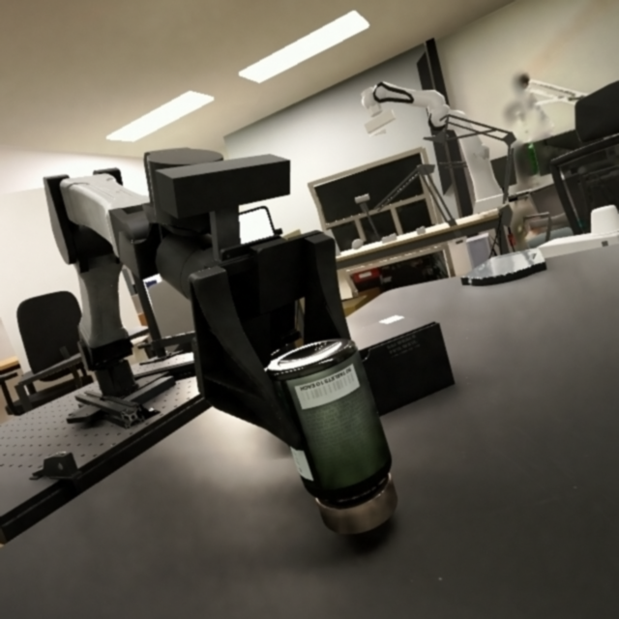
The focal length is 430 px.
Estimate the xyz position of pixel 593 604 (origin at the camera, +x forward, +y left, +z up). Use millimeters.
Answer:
(205, -134, -139)

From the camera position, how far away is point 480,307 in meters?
0.791

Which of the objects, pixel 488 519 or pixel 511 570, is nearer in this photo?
pixel 511 570

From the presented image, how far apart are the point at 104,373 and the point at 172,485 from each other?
42.2 centimetres

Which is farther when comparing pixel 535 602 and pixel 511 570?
pixel 511 570

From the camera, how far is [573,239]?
4.489 ft

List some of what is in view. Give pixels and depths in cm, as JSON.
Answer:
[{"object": "black box", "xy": [402, 369], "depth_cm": 47.2}, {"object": "green bottle", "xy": [358, 443], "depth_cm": 26.6}, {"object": "light grey plate", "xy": [527, 260], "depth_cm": 98.6}]

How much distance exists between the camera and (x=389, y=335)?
1.589ft

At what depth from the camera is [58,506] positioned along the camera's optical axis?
1.752 feet

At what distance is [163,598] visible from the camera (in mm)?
294

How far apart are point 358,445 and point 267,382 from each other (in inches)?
2.67

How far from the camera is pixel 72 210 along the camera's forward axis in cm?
54.1

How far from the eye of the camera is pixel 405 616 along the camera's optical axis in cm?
22.7

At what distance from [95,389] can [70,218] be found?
681mm

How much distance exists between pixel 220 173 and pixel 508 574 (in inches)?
11.27

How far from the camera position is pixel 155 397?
2.689ft

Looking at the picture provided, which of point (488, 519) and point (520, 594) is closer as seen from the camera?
point (520, 594)

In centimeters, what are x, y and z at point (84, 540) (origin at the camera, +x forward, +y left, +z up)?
(40.0, 20.8, -21.3)
